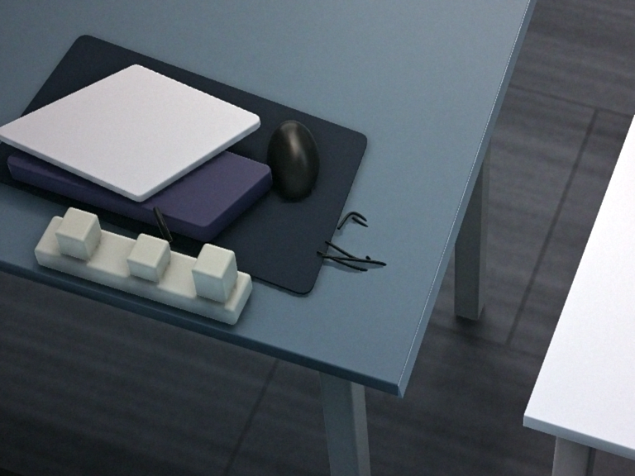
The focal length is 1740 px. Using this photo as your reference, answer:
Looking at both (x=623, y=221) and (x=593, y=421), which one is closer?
(x=593, y=421)

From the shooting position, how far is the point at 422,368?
2705 millimetres

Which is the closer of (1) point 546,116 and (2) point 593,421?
(2) point 593,421

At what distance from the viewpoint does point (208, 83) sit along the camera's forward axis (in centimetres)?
210.3

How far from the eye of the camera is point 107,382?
2.72 metres

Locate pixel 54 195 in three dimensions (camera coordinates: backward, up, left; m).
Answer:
(-2.023, 0.049, 0.305)

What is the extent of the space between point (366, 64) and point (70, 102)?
0.36 metres

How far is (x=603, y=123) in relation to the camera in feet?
9.68

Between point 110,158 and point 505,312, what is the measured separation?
950 mm

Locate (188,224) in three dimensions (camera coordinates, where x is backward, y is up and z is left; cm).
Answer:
(-195.4, 1.5, 14.4)

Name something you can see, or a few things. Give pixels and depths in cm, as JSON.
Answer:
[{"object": "white box", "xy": [136, 105], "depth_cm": 203.6}, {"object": "purple box", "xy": [220, 187], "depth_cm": 197.8}, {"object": "mouse", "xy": [295, 167], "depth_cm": 199.0}, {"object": "power strip", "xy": [189, 289], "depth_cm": 190.8}]

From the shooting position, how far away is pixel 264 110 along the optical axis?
2.08 m

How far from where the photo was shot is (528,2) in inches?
84.72

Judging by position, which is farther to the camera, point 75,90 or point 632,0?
point 632,0

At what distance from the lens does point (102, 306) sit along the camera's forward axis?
2.80 meters

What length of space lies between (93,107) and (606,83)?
1.23m

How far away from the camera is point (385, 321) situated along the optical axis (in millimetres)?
1907

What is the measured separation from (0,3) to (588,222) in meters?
1.09
